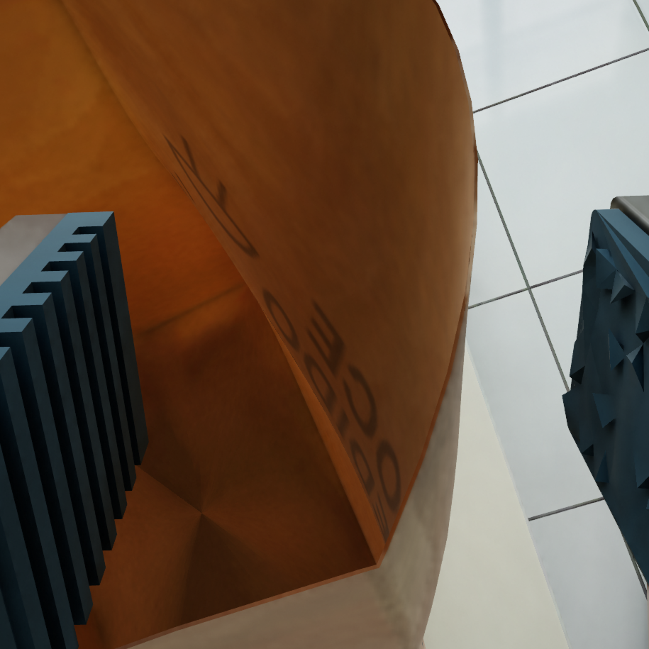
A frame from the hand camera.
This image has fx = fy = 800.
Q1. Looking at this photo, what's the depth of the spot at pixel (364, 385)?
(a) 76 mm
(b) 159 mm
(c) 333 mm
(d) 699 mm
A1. (b) 159 mm

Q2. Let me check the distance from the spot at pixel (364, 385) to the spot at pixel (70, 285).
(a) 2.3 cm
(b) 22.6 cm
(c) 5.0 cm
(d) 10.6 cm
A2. (d) 10.6 cm

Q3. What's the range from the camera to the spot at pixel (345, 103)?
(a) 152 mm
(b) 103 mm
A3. (b) 103 mm

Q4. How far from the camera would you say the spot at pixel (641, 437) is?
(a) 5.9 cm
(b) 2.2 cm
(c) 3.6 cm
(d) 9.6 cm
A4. (a) 5.9 cm

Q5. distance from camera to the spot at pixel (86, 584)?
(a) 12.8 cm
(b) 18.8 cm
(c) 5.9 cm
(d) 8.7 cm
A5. (c) 5.9 cm

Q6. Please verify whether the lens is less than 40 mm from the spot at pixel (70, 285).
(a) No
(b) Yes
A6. (a) No

